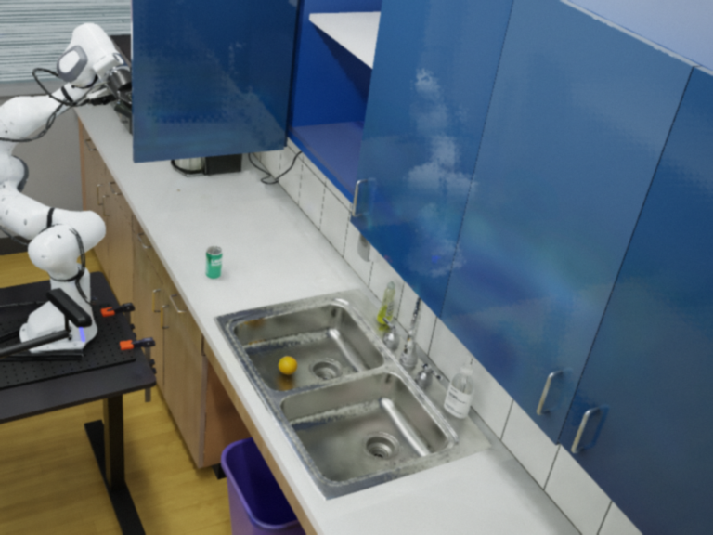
- From the camera, how far is the clear pump bottle at x=458, y=397? Report lengths in m. Number only.
= 2.48
- From the camera, how far is the cabinet door at x=188, y=385? Report lengths in m. Number only.
= 3.13
- From the camera, how far is the dish soap bottle at x=388, y=292? Report lengths in m. Number only.
= 2.79
- From the camera, how far is the surface at x=585, y=154? Report lengths in m. Number only.
= 1.46
- From the camera, how far is the surface at x=700, y=464? Report lengths in m. Number only.
= 1.34
- From the camera, how far is the surface at x=78, y=474? Report lengths in m. Number only.
= 3.23
- Give me the depth of the surface at x=584, y=95. Report lengths in m. Number only.
= 1.43
- How far do you reckon the clear pump bottle at x=458, y=397 is from the cabinet door at x=188, y=385? Report lengths in m. Number only.
= 1.13
